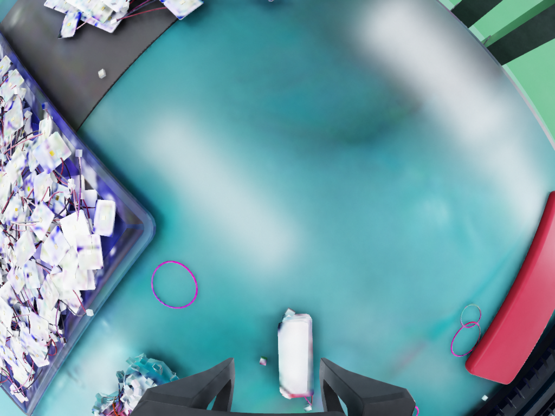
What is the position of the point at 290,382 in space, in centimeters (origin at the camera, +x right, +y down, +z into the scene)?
(0.9, 11.8, 16.9)

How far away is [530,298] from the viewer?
16.1 centimetres

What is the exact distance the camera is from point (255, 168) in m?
0.171

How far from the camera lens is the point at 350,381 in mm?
99

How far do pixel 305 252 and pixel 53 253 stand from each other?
179 millimetres

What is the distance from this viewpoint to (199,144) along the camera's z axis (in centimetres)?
17.0

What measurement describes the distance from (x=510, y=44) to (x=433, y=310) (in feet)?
1.567

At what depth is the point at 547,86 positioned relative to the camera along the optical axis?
0.962m

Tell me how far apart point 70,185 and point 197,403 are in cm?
15.9

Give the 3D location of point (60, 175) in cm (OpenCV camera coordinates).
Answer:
(-15.3, -2.3, 16.0)

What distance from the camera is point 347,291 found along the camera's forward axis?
176 mm

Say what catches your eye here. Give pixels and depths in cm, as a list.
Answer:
- white square card (57, 253): 16.0 cm
- white rectangular block (296, 361): 16.8 cm
- red rectangular slab (530, 300): 16.1 cm

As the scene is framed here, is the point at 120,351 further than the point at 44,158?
Yes

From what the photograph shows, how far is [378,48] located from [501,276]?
196mm

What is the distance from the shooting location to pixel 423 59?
164mm

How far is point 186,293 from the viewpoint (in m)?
0.177

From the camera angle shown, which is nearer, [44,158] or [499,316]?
[44,158]
